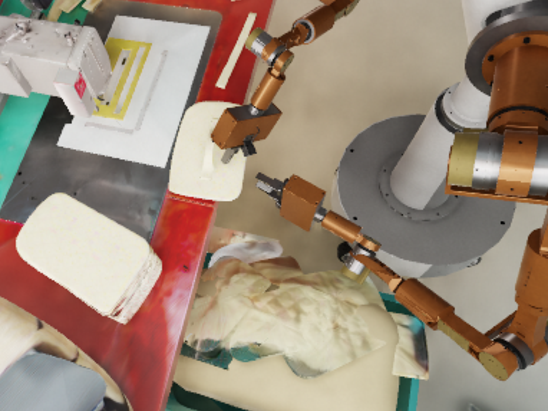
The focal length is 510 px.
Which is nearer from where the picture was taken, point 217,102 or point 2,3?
point 217,102

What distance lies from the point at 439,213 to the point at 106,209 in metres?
1.044

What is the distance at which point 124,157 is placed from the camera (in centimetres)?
125.4

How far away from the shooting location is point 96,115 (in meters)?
1.271

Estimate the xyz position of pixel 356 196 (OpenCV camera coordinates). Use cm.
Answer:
(25.2, -3.0, 173.4)

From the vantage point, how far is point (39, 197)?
1.202 metres

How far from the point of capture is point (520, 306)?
0.906 m

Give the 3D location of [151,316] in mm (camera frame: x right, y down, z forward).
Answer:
(-276, 247, 1100)

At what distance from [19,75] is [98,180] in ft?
1.016

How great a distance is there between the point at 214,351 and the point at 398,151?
36.33 inches

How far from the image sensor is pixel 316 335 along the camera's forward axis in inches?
52.99

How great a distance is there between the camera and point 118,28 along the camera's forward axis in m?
1.419

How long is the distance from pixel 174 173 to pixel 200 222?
0.477ft

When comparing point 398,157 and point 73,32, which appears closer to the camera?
point 73,32

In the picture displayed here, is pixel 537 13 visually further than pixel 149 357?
No

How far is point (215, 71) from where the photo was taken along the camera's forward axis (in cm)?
137.0

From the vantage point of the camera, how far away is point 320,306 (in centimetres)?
139.3

